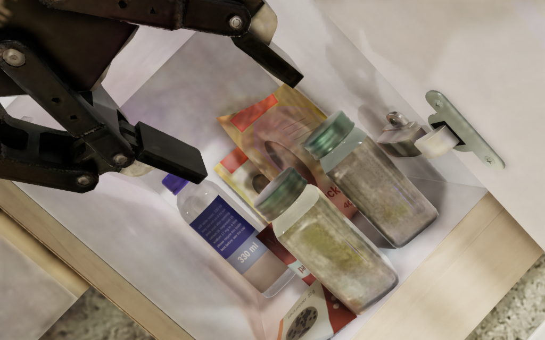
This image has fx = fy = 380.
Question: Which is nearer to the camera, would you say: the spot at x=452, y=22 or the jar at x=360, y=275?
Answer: spot at x=452, y=22

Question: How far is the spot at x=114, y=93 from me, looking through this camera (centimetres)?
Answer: 44.7

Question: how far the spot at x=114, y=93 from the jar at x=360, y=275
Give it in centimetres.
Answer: 34.4

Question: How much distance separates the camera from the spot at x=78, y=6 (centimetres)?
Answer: 11.3

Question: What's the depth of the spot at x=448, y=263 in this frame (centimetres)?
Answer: 28.0

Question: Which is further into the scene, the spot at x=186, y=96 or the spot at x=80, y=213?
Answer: spot at x=186, y=96

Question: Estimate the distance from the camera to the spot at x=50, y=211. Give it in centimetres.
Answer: 24.8

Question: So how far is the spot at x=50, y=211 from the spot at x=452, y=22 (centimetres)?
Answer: 25.6

